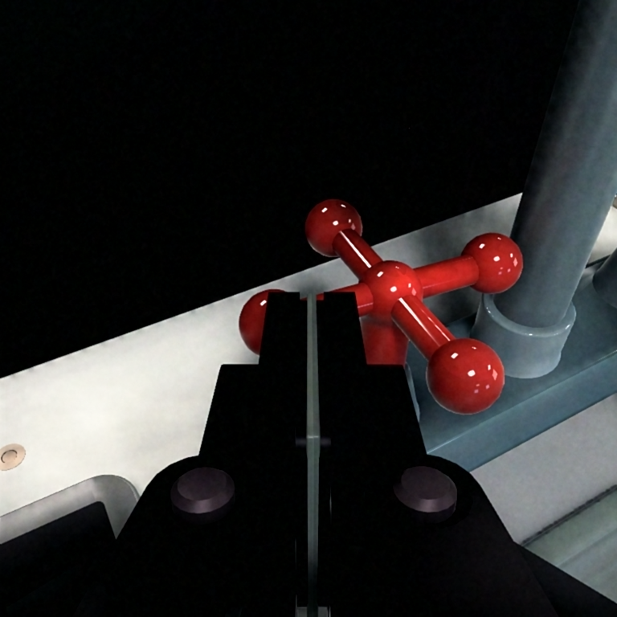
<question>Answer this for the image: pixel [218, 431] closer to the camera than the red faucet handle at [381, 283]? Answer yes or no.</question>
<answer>yes</answer>
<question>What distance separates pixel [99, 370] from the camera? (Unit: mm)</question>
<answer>approx. 180 millimeters</answer>
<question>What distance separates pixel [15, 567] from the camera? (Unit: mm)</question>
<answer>approx. 135 millimeters</answer>
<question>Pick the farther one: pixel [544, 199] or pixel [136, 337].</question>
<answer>pixel [136, 337]</answer>
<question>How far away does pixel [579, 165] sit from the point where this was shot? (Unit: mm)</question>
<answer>approx. 113 millimeters</answer>
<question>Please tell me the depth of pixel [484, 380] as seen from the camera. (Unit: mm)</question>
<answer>approx. 97 millimeters</answer>
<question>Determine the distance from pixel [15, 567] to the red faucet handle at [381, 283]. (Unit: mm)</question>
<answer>approx. 102 millimeters</answer>
